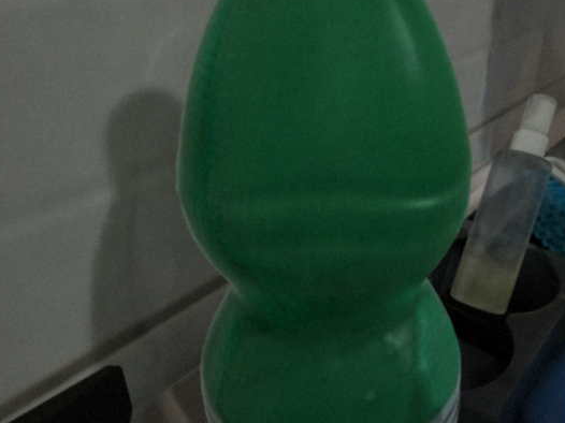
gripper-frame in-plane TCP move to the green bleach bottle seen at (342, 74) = left by 2 millimeters / up by 64 millimeters
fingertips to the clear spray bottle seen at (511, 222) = 242 millimeters
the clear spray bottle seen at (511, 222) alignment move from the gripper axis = right by 107 millimeters / down by 63 millimeters
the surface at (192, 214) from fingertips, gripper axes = left by 37 millimeters / up by 32 millimeters / forward by 22 millimeters
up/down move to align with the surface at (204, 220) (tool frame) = up by 32 millimeters
